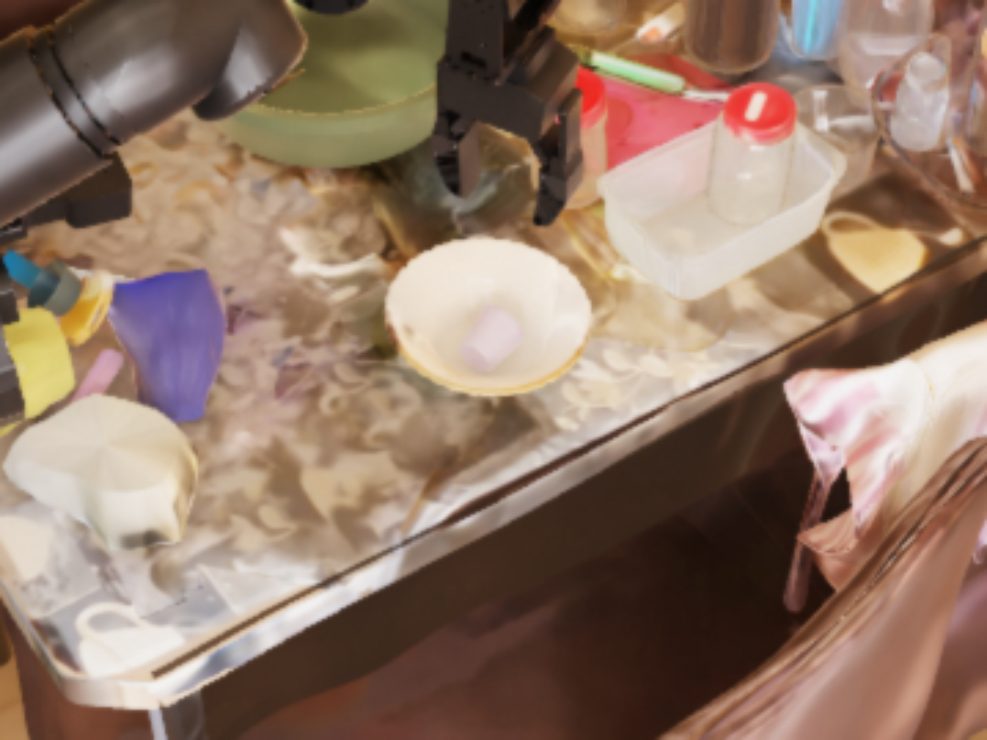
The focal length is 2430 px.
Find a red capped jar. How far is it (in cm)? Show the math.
Pixel: (743, 185)
Edge pixels: (709, 165), (788, 177)
Size in the image = √((788 − 709)² + (177 − 165)²) = 80 px
Actual size ≈ 6.3 cm
Distance = focal length × actual size ÷ size in the image = 2430 × 6.3 ÷ 80 = 191.4 cm
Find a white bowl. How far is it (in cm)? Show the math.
Pixel: (490, 273)
Edge pixels: (385, 316), (593, 316)
Size in the image = 593 − 385 = 208 px
Actual size ≈ 15.7 cm
Distance = focal length × actual size ÷ size in the image = 2430 × 15.7 ÷ 208 = 183.4 cm
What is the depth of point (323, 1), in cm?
137.3
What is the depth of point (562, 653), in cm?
201.3
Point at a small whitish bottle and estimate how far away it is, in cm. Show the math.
Pixel: (927, 94)
Edge pixels: (896, 95), (948, 108)
Size in the image = √((948 − 896)² + (108 − 95)²) = 54 px
Actual size ≈ 4.3 cm
Distance = focal length × actual size ÷ size in the image = 2430 × 4.3 ÷ 54 = 193.5 cm
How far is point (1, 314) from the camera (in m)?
1.683
